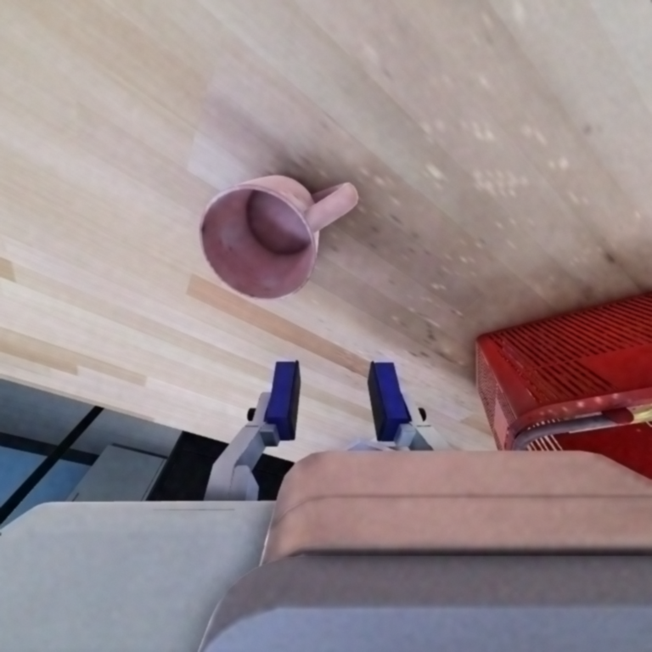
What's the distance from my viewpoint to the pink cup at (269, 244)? approx. 0.248 m
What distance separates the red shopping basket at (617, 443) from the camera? approx. 0.294 m
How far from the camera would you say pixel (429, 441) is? approx. 0.091 m
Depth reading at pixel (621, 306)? approx. 0.273 m
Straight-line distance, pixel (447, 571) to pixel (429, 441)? approx. 0.064 m
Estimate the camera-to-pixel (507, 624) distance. approx. 0.029 m
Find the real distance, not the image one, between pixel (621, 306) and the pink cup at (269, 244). approx. 0.419 m
